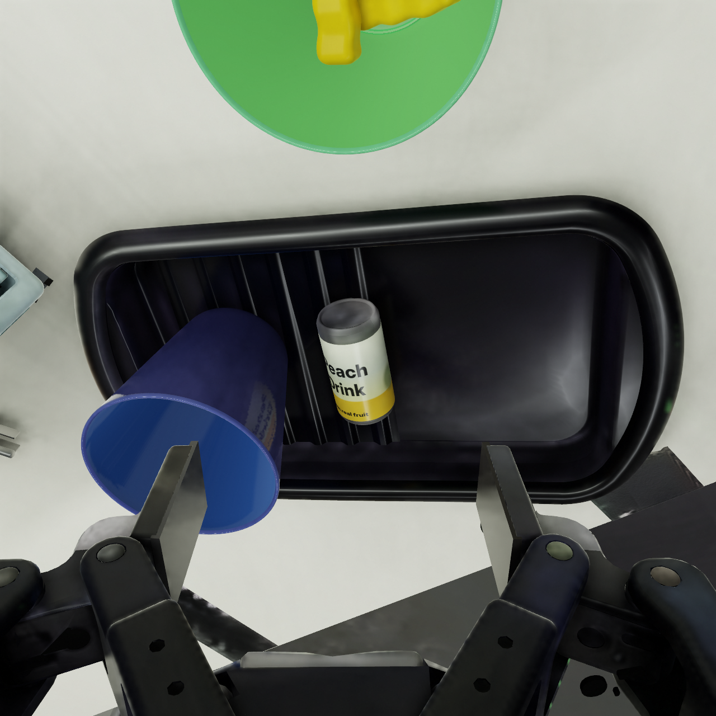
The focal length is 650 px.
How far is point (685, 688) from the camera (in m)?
0.121
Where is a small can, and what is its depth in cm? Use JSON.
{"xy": [353, 317], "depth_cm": 27.4}
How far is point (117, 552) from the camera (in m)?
0.126
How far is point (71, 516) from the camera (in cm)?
42.7
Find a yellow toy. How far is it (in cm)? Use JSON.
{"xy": [333, 38], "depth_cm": 19.1}
